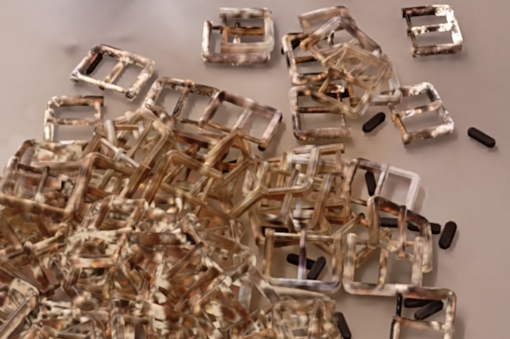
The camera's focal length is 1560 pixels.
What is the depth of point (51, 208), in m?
0.466
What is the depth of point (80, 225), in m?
0.466
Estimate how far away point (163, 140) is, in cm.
48.6
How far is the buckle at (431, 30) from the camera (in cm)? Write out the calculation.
Physical span ≈ 1.8 cm
Edges: (406, 33), (458, 28)
Apparent span = √((458 - 406)² + (33 - 28)²) = 52 px
Distance from the camera = focal length × physical span / apparent span = 1560 × 1.8 / 52 = 54.0 cm
